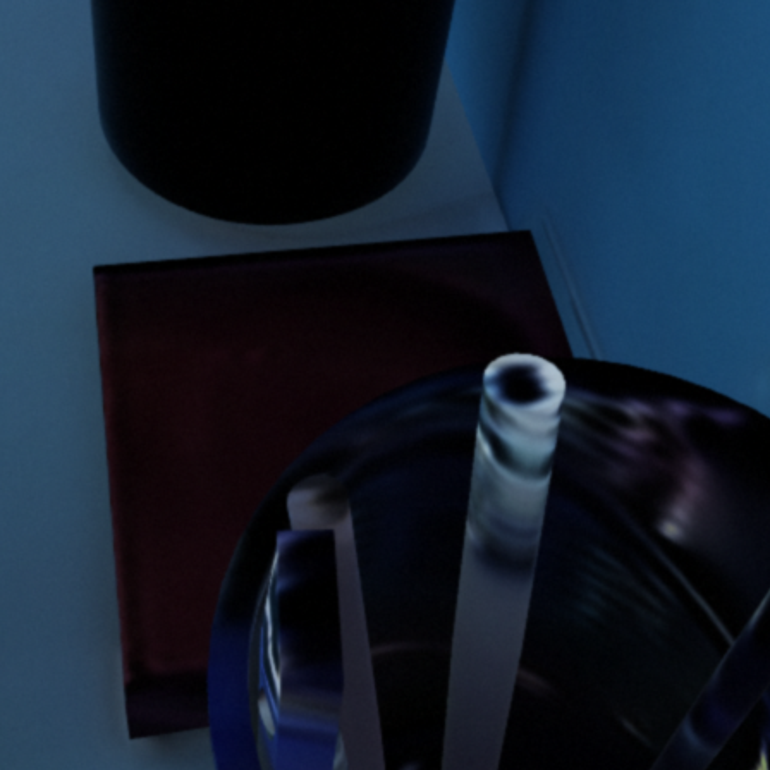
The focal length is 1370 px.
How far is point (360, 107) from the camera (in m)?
0.31
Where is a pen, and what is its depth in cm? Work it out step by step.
Location: (483, 671)
Edges: (457, 597), (529, 606)
Size in the image = √((529 − 457)² + (606 − 597)²) = 73 px
Actual size ≈ 1.0 cm
Depth = focal length × actual size ÷ size in the image = 1370 × 1.0 ÷ 73 = 18.8 cm
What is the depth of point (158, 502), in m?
0.26
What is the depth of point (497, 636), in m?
0.20
